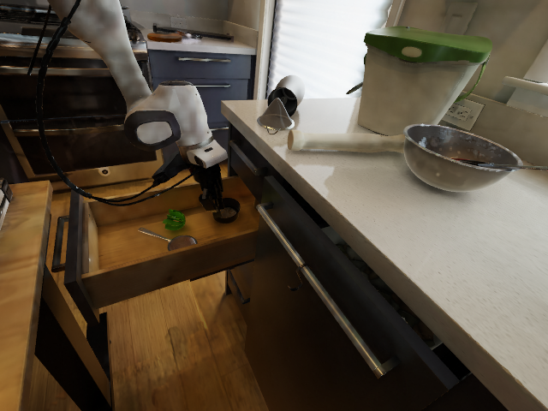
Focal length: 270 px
How far from the white bin at 415,91 is the steel mixing bowl at 439,145?

14.1 centimetres

Can you tell how far the rolling pin at 332,140 is from the camera?

55.7 centimetres

The steel mixing bowl at 439,145 vs the spot at 74,81: is the first one farther from the camera?

no

Determine whether the mesh strainer at 275,113 is positioned at a distance of less than 30 centimetres from the camera.

no

